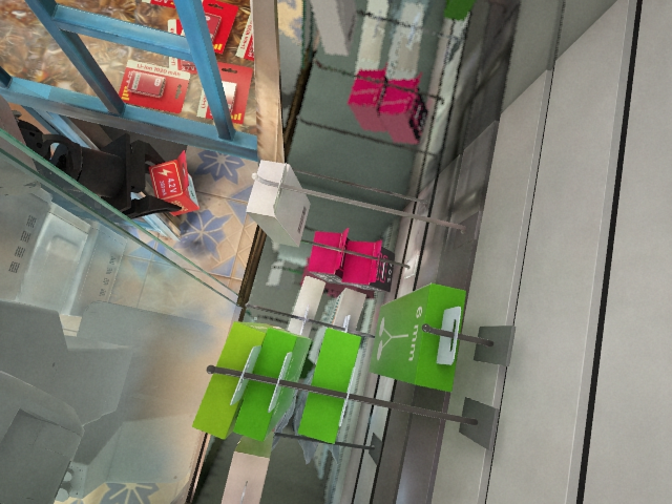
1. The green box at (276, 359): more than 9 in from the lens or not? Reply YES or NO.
YES
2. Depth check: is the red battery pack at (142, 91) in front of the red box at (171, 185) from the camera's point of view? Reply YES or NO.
NO
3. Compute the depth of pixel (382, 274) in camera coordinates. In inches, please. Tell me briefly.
Maybe 28.6 in.
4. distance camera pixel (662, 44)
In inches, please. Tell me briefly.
That's 10.3 in.
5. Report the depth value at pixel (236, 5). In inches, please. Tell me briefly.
Approximately 34.3 in.
